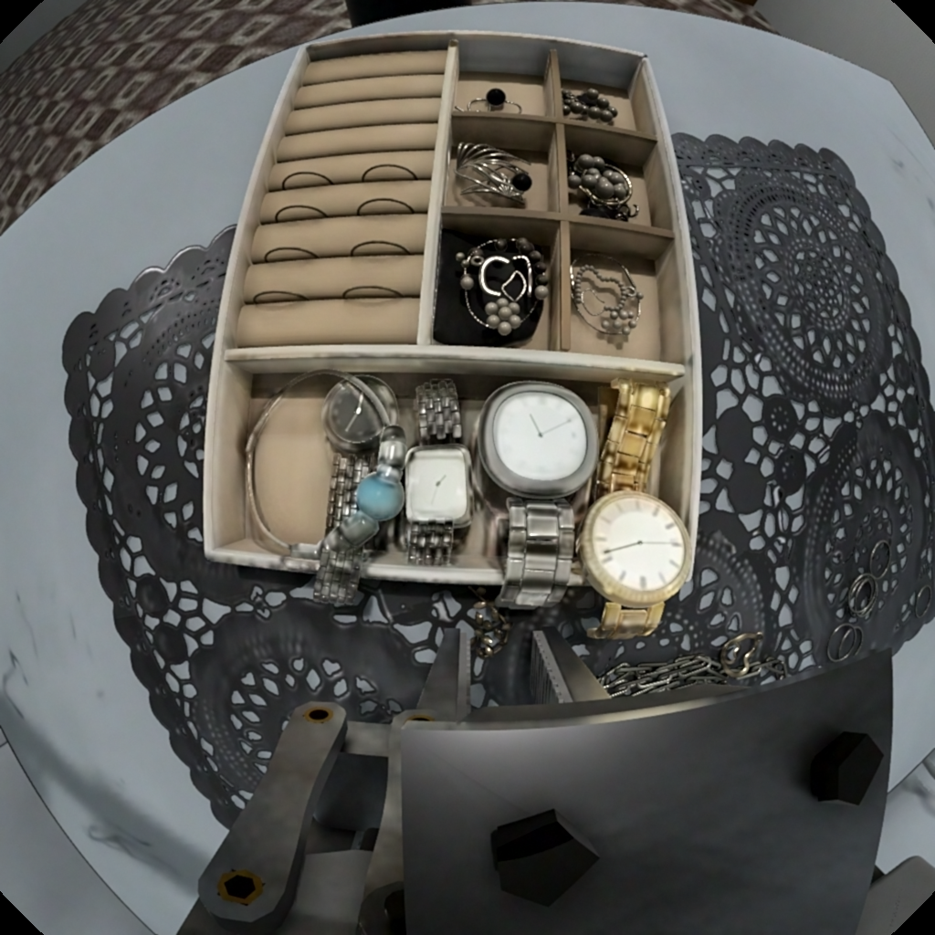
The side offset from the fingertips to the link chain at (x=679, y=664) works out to seven centimetres to the right.
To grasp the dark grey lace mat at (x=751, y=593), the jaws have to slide right.
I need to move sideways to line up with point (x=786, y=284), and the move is thirteen centimetres to the right.
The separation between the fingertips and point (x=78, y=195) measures thirty-three centimetres.
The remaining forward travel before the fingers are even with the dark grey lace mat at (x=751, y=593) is two centimetres.
